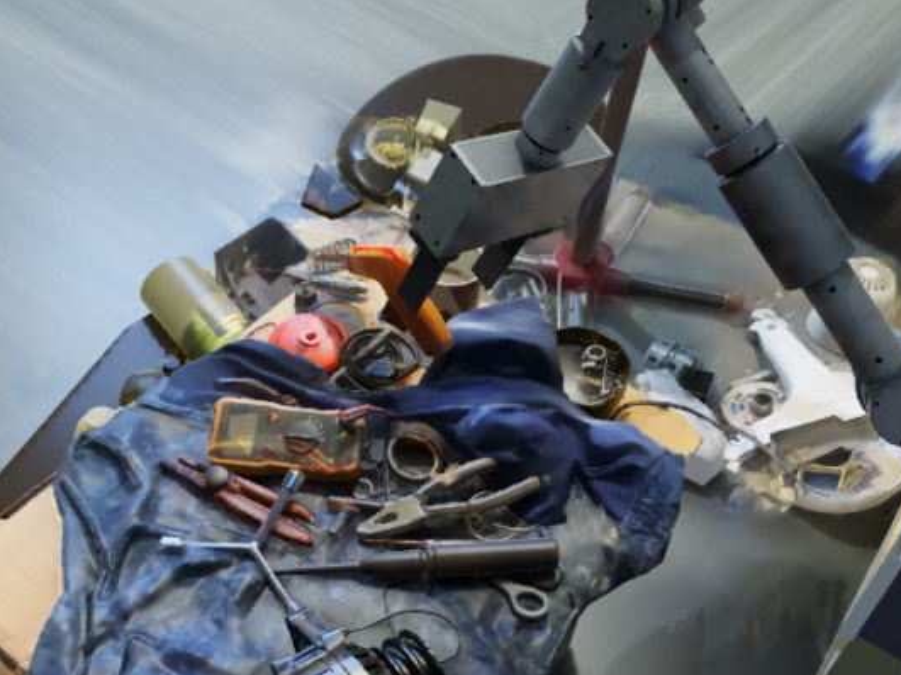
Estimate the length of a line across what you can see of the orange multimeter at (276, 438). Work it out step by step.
True size ≈ 15.7 cm
Opposite edges: (210, 435), (364, 444)
Apparent size = sqrt((364 - 210)^2 + (444 - 435)^2) = 154 px
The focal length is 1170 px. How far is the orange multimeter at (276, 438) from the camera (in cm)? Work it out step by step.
Depth = focal length * true size / apparent size = 1170 * 15.7 / 154 = 119.3 cm
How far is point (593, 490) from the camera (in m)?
1.213
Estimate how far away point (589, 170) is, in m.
0.932
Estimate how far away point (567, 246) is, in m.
2.081
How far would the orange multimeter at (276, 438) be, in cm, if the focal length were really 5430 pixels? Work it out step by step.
Depth = focal length * true size / apparent size = 5430 * 15.7 / 154 = 553.6 cm
